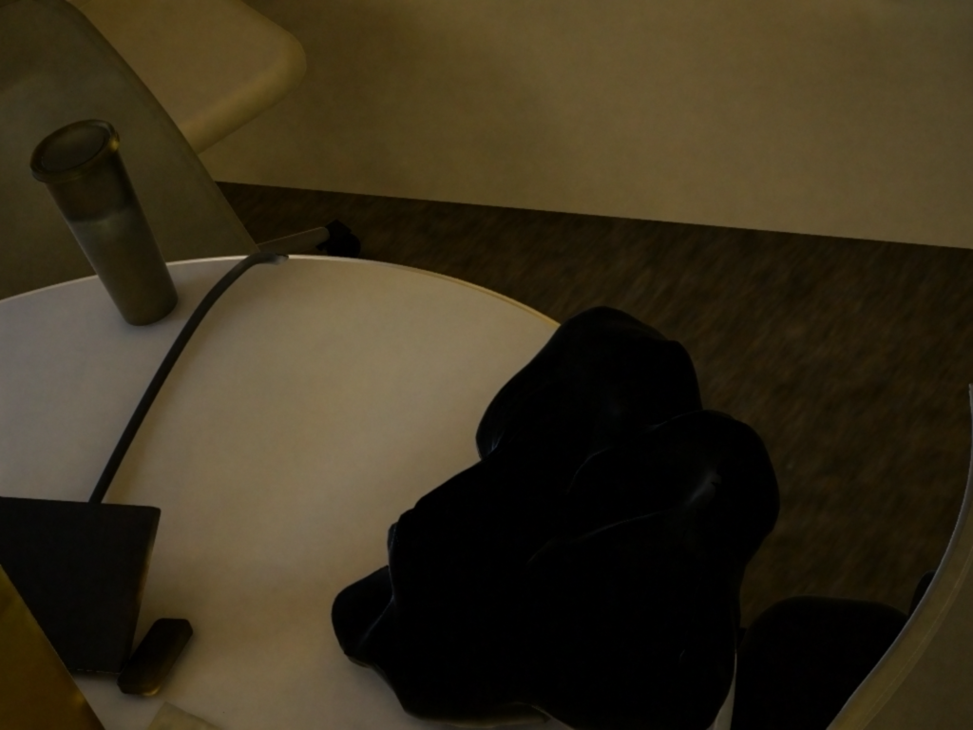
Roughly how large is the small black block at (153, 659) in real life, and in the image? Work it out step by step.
Physical size: about 8.3 cm
Endpoints: (130, 694), (181, 618)
Size in the image = sqrt((181 - 130)^2 + (694 - 618)^2) = 92 px
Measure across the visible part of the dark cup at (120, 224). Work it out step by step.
Physical size: about 21.8 cm
Endpoints: (59, 128), (173, 309)
Size in the image = sqrt((173 - 59)^2 + (309 - 128)^2) = 214 px
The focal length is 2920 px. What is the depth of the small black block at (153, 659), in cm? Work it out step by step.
Distance = focal length * physical size / size in the image = 2920 * 8.3 / 92 = 263.4 cm
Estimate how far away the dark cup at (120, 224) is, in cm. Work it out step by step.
Distance = focal length * physical size / size in the image = 2920 * 21.8 / 214 = 297.5 cm
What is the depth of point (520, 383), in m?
2.473
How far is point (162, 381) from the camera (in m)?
2.860
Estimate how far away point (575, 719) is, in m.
2.278
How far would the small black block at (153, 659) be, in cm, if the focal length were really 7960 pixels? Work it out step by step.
Distance = focal length * physical size / size in the image = 7960 * 8.3 / 92 = 718.1 cm
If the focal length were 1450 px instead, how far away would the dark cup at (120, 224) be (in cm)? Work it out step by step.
Distance = focal length * physical size / size in the image = 1450 * 21.8 / 214 = 147.7 cm
